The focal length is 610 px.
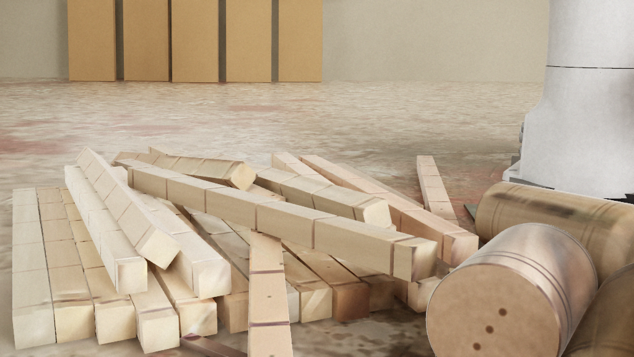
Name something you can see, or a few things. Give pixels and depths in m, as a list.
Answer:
- grooved stick [192,194]: 0.490 m

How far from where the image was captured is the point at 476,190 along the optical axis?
758mm

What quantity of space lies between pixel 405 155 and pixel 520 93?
146.6 cm

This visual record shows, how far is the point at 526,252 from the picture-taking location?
289 mm

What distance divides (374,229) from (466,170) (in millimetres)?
547

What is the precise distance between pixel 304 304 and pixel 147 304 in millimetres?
96

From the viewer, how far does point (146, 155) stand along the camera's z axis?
2.456 feet

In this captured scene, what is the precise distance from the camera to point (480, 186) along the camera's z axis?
2.565 feet

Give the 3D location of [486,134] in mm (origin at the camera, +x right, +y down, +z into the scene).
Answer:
(341, -88, 1233)

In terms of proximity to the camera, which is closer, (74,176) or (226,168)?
(226,168)

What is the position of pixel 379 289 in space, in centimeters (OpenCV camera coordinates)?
(4.2, 7.4, 41.1)

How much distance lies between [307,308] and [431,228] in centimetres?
12.4

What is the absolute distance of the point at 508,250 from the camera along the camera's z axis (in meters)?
0.288

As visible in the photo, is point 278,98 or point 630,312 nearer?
point 630,312

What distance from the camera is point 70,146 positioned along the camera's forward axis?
104.4cm

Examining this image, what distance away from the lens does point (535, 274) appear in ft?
0.869

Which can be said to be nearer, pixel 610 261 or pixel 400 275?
pixel 400 275

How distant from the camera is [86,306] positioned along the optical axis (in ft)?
1.205
